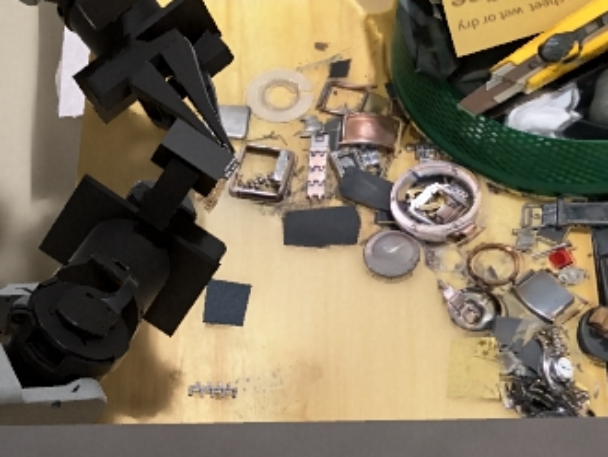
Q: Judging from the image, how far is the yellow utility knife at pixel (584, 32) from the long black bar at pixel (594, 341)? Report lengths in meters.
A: I get 0.23 m.
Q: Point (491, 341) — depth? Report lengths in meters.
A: I'd say 1.96 m.
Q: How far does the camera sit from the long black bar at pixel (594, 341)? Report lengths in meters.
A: Approximately 1.96 m.
